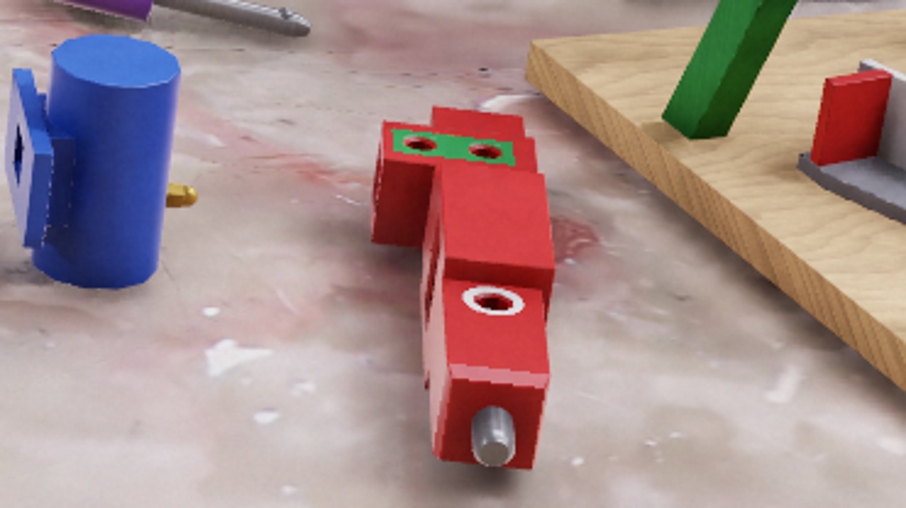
What is the maximum extent of the bearing at (98, 116)? (in cm) Return JSON. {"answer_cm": 5.2}
Could you work out the distance between the bearing at (98, 116) and the headstock at (496, 264)? (in cm) Return JSON. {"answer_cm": 8.6}
The bearing at (98, 116) is how far from the camera? (in cm) Return JSON. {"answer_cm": 82.7}
